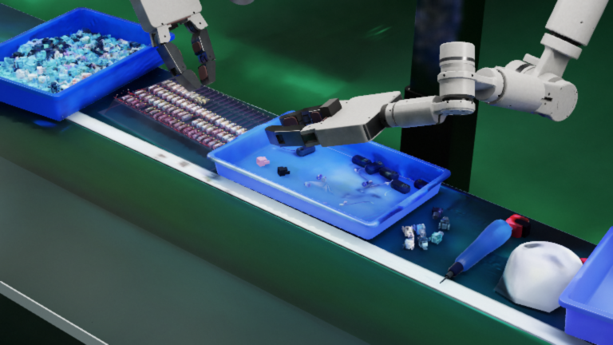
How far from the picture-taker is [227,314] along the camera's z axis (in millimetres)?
2226

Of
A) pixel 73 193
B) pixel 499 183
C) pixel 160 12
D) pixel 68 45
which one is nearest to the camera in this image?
pixel 73 193

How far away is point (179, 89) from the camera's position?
2.942 m

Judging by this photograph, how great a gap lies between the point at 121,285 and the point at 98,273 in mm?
60

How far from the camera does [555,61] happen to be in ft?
8.410

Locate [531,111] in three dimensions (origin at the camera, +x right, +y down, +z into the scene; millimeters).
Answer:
(447, -121, 2466)

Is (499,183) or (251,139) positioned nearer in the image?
(251,139)

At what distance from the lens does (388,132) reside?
4486 mm

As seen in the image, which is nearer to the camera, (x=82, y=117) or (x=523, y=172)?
(x=82, y=117)

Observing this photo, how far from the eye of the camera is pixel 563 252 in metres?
2.282

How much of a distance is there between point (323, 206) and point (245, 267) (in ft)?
0.706

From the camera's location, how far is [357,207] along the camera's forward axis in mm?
2554

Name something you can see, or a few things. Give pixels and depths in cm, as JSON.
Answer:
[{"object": "white rail", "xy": [87, 121], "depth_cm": 284.8}]

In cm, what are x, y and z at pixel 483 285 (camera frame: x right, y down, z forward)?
(33.1, 21.2, 233.3)

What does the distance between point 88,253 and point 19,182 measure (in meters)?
0.319

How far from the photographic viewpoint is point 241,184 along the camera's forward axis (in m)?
2.629

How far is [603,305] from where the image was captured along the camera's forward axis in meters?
2.279

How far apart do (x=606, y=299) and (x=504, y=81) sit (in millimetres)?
452
